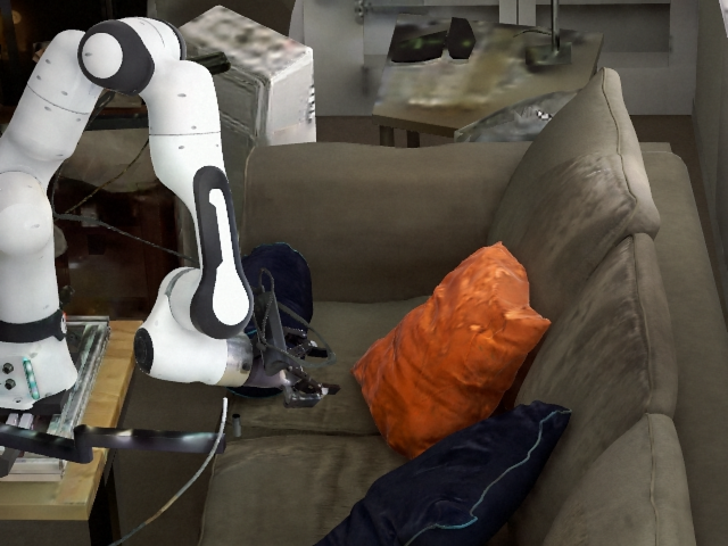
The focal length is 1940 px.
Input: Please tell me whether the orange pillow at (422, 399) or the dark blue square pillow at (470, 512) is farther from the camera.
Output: The orange pillow
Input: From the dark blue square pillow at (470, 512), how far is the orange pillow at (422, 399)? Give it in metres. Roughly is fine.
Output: About 0.7 m
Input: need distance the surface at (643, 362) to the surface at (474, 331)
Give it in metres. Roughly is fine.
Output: About 0.5 m
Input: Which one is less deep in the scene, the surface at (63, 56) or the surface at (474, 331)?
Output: The surface at (63, 56)
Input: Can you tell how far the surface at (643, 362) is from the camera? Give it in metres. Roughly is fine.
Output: About 3.1 m
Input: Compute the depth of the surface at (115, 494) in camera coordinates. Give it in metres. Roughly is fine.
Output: About 3.3 m
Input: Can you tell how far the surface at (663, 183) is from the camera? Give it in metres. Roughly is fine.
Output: About 4.0 m
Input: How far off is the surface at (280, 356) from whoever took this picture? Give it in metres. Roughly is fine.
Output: About 3.0 m
